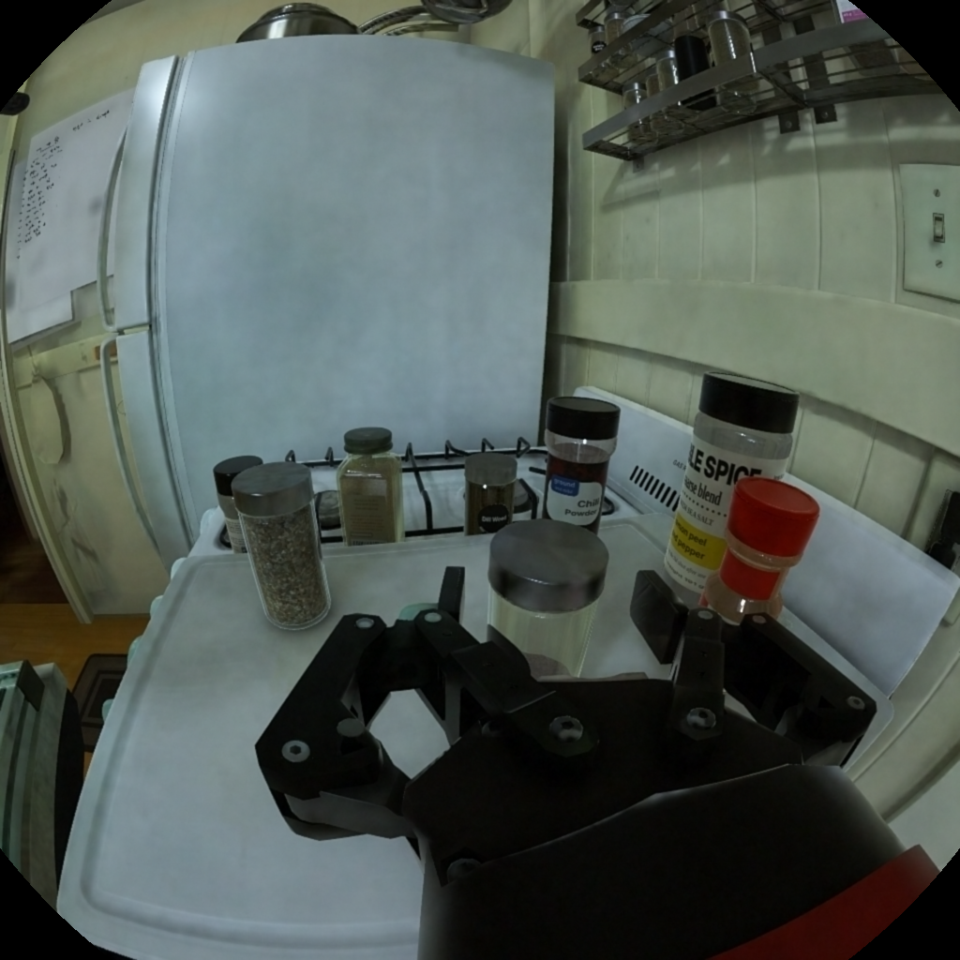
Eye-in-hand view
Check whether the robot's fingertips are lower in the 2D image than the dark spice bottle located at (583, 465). Yes.
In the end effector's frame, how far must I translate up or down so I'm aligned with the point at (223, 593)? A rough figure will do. The up/down offset of the point at (223, 593) from the tool axis, in the gripper's frame, is 0.05 m down.
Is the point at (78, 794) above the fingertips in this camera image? No.
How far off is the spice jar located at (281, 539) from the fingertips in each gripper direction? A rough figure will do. That's 0.13 m to the left, 0.01 m up and 0.03 m forward.
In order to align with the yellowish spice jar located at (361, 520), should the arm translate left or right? Going by the photo, left.
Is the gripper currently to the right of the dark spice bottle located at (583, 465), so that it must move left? no
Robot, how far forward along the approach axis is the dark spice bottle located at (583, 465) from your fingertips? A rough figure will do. It's 0.10 m.
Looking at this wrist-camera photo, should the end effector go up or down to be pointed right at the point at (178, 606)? Move the hand down.
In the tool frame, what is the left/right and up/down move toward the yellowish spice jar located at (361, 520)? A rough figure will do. The alignment correction needed for the yellowish spice jar located at (361, 520) in the gripper's own frame is 0.13 m to the left and 0.03 m down.
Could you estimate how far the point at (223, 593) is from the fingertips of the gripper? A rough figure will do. 0.22 m away.
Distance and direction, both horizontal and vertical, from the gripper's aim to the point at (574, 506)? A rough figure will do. Move 0.03 m to the right and 0.00 m up.
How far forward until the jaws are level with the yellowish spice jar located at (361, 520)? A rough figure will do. That'd be 0.18 m.
